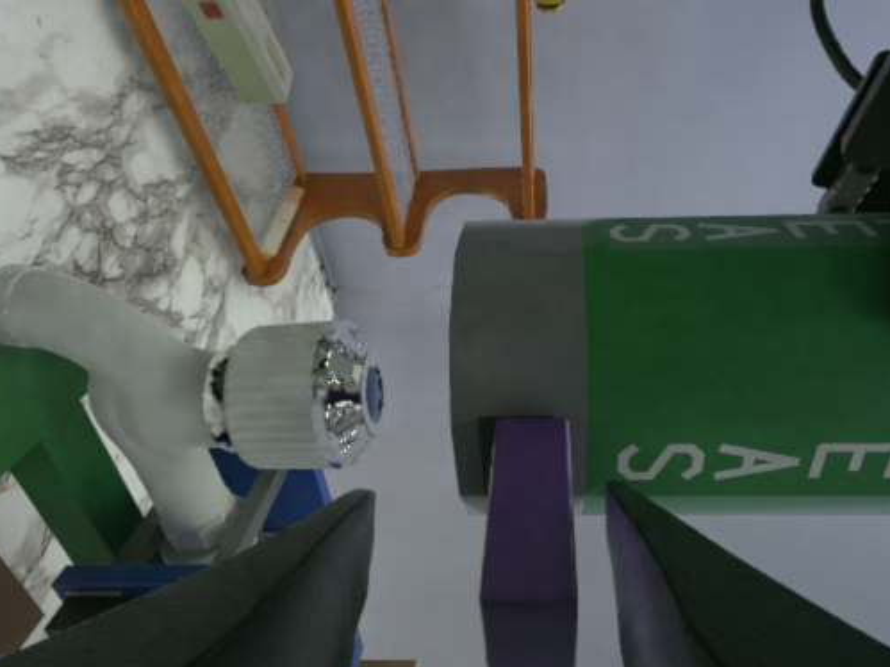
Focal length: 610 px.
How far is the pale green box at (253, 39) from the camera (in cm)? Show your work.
True span ≈ 5.5 cm
Edges: (219, 60), (272, 29)
Apparent span = sqrt((272 - 219)^2 + (60 - 29)^2) = 61 px
Distance from the camera = focal length * true span / apparent span = 610 * 5.5 / 61 = 55.0 cm
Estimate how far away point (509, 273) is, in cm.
12.4
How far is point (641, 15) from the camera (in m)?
0.64
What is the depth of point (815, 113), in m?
0.71
